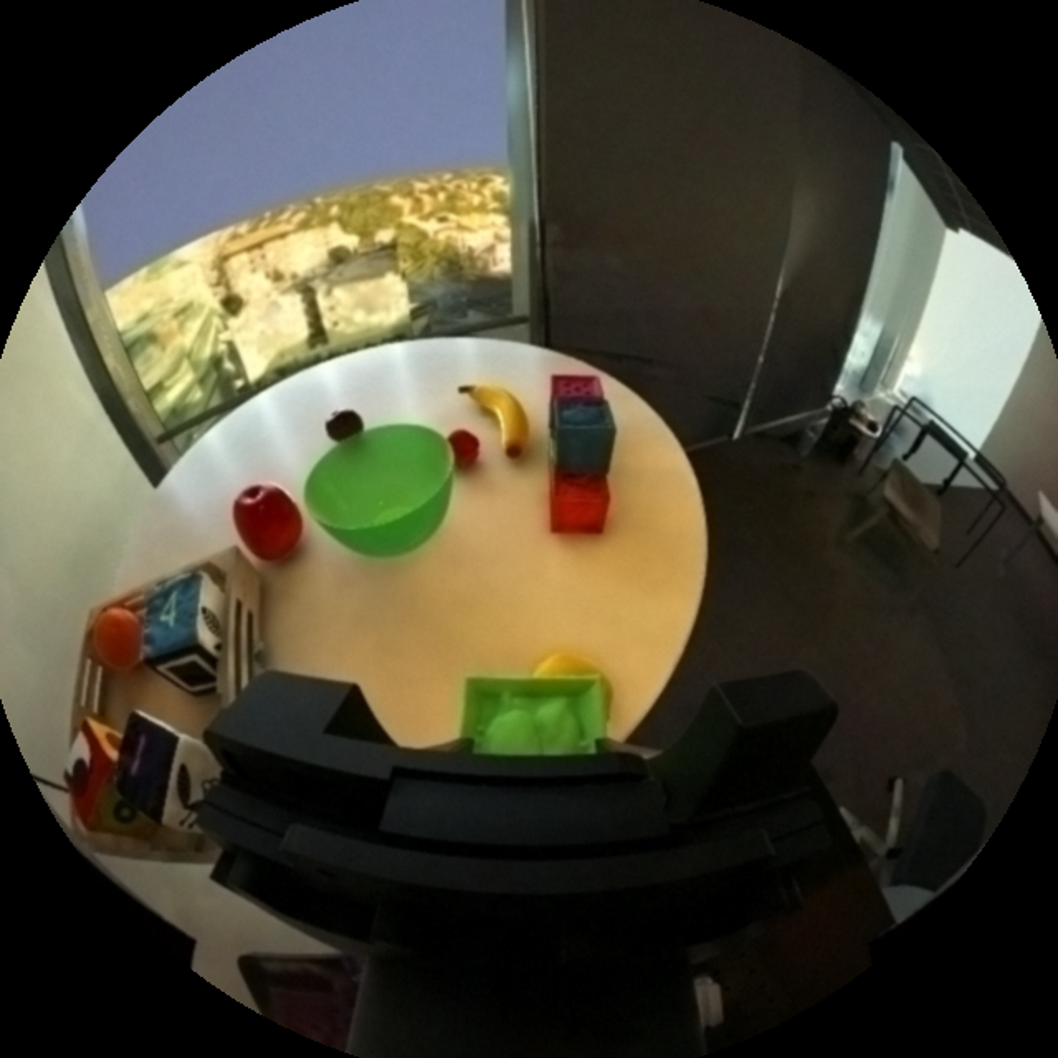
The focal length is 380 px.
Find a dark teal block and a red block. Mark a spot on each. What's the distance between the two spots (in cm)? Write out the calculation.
Dark teal block: at (572, 438), depth ≈ 34.3 cm
Red block: at (567, 496), depth ≈ 35.2 cm
Difference across the image ≈ 5.3 cm
Depth difference = 35.2 - 34.3 = 0.9 cm
Straight-line distance = √(difference across the image² + depth difference²) = √(5.3² + 0.9²) = 5.4 cm
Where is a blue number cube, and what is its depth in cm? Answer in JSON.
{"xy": [169, 629], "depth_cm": 21.4}
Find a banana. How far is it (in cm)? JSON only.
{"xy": [513, 445], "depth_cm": 45.2}
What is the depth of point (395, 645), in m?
0.312
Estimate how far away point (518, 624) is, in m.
0.327
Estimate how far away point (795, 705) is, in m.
0.041
